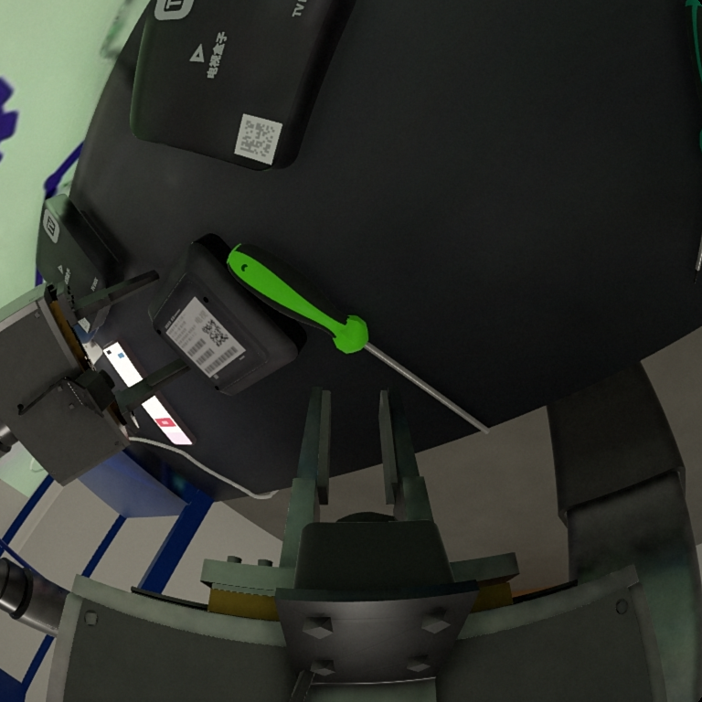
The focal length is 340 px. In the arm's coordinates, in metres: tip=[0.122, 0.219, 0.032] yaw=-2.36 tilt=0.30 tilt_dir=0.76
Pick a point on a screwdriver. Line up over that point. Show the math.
Screwdriver: at (258, 266)
Going straight down, the gripper lands at: (396, 292)
Gap right in the image ~ -0.080 m
Gap up in the image ~ 0.019 m
Image right, in the arm's axes = (cos(yaw), sin(yaw)) = (cos(-2.36), sin(-2.36)) = (-0.710, -0.704)
Image up, in the arm's axes = (-sin(yaw), cos(yaw)) = (0.704, -0.710)
Move = gap right * image right + gap up * image up = -0.080 * (-0.710, -0.704) + 0.019 * (0.704, -0.710) = (0.070, 0.043) m
Target = tip + move = (0.122, 0.219) + (0.070, 0.043) = (0.192, 0.262) m
Length of the move = sqrt(0.070**2 + 0.043**2) = 0.082 m
Already lined up (within 0.02 m)? 0.082 >= 0.02, so no
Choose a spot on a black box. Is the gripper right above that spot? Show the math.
Black box: at (214, 328)
Going straight down, the gripper lands at: (396, 292)
Gap right in the image ~ -0.119 m
Gap up in the image ~ -0.029 m
Image right, in the arm's axes = (cos(yaw), sin(yaw)) = (cos(-2.36), sin(-2.36)) = (-0.710, -0.704)
Image up, in the arm's axes = (-sin(yaw), cos(yaw)) = (0.704, -0.710)
Move = gap right * image right + gap up * image up = -0.119 * (-0.710, -0.704) + (-0.029) * (0.704, -0.710) = (0.064, 0.104) m
Target = tip + move = (0.122, 0.219) + (0.064, 0.104) = (0.186, 0.323) m
Length of the move = sqrt(0.064**2 + 0.104**2) = 0.122 m
Lined up (within 0.02 m)? 0.122 >= 0.02, so no
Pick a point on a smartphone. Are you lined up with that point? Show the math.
Smartphone: at (175, 430)
Going straight down, the gripper lands at: (396, 292)
Gap right in the image ~ -0.264 m
Gap up in the image ~ -0.236 m
Image right, in the arm's axes = (cos(yaw), sin(yaw)) = (cos(-2.36), sin(-2.36)) = (-0.710, -0.704)
Image up, in the arm's axes = (-sin(yaw), cos(yaw)) = (0.704, -0.710)
Move = gap right * image right + gap up * image up = -0.264 * (-0.710, -0.704) + (-0.236) * (0.704, -0.710) = (0.021, 0.353) m
Target = tip + move = (0.122, 0.219) + (0.021, 0.353) = (0.143, 0.572) m
Length of the move = sqrt(0.021**2 + 0.353**2) = 0.354 m
Lined up (within 0.02 m)? 0.354 >= 0.02, so no
